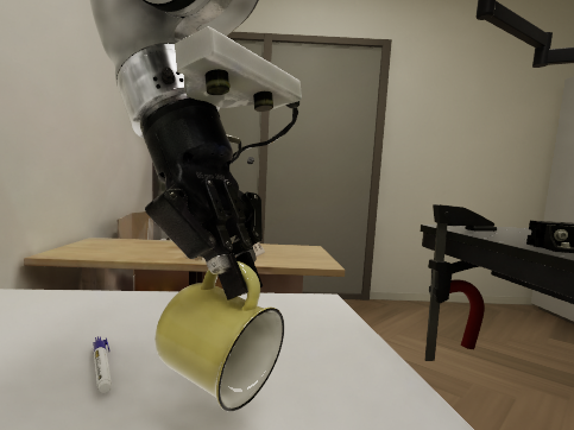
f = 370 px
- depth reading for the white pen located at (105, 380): 38.8 cm.
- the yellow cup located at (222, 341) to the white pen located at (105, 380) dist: 19.8 cm.
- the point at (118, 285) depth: 186.5 cm.
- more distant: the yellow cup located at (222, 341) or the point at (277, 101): The point at (277, 101).
